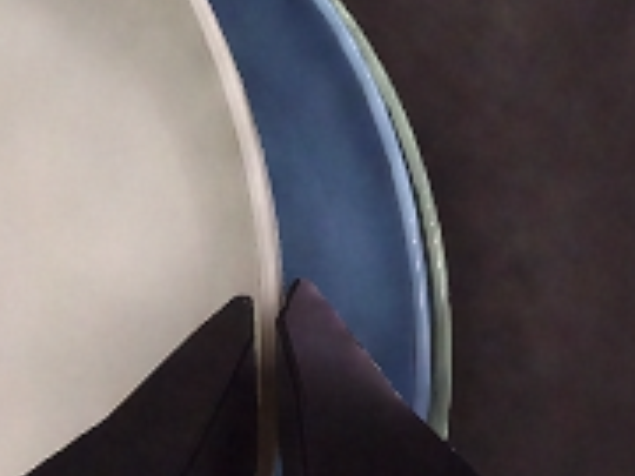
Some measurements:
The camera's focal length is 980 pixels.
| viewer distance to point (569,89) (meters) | 0.178 |
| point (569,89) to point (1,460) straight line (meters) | 0.120 |
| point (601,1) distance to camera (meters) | 0.176 |
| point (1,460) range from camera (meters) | 0.168 |
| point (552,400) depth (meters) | 0.175 |
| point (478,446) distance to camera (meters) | 0.180 |
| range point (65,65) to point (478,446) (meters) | 0.100 |
